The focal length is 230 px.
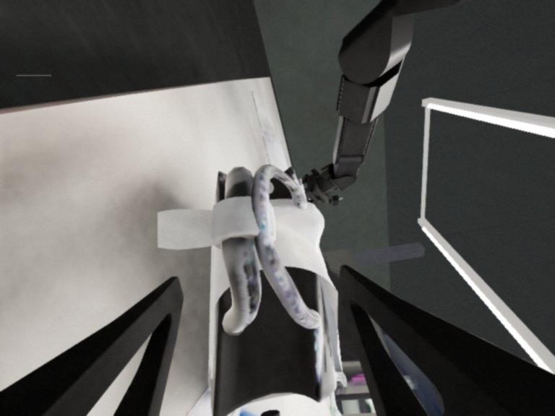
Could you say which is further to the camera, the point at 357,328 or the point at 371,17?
the point at 371,17

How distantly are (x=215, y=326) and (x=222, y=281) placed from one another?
0.152ft

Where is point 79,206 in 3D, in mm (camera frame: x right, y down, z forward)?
(-122, -1, 142)

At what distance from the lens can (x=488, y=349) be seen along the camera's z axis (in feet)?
0.172

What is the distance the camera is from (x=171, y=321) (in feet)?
0.307

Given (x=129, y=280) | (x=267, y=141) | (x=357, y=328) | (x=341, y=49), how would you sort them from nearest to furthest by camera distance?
(x=357, y=328) < (x=129, y=280) < (x=341, y=49) < (x=267, y=141)

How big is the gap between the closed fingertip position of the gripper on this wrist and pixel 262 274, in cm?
8.7

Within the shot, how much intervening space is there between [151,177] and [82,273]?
0.101 meters

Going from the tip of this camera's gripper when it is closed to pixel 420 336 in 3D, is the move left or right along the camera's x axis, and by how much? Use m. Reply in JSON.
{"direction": "right", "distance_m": 0.043}

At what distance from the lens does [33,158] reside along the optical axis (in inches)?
4.88

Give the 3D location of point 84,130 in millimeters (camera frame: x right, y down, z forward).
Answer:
(-130, -52, 156)

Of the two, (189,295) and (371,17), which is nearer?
(189,295)

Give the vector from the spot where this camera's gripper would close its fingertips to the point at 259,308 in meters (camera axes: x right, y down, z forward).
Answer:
(-0.007, 0.044, 0.071)

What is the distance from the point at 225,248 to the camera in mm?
101

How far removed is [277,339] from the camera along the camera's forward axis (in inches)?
6.71

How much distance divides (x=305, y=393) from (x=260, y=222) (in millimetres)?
123

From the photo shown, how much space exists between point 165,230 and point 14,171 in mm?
90

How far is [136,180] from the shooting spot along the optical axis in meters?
0.193

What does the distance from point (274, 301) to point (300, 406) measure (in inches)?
23.40

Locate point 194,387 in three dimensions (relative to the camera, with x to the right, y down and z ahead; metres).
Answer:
(-0.076, 0.164, 0.211)

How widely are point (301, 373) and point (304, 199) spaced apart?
0.403 feet

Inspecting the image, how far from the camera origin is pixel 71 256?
133 millimetres

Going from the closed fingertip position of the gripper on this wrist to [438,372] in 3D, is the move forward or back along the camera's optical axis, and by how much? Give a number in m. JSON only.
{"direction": "back", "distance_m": 0.056}

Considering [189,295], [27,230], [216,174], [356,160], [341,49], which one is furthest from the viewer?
[356,160]

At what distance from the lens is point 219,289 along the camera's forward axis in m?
0.158

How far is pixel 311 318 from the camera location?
129 mm

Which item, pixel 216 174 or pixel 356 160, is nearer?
pixel 216 174
